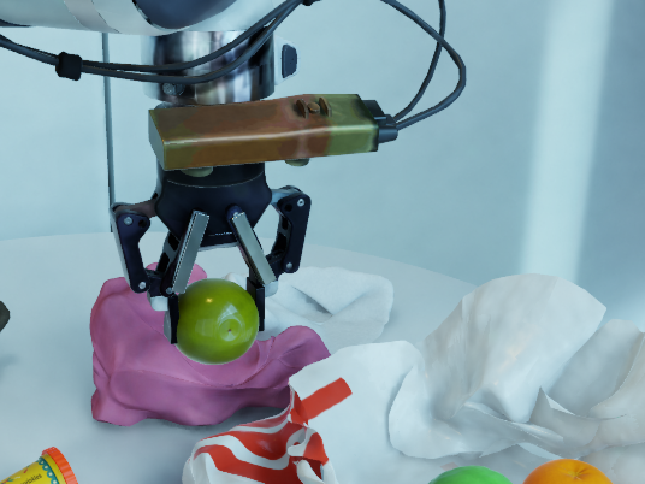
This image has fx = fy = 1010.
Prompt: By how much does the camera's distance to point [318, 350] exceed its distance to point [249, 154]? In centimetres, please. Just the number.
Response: 34.1

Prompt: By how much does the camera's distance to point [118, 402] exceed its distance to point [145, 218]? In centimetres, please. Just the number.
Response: 17.8

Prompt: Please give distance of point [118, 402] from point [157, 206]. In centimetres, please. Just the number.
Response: 24.4

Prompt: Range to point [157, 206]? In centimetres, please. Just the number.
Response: 68.3

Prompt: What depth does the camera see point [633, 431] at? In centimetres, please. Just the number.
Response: 71.1

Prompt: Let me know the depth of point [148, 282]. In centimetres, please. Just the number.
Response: 69.5

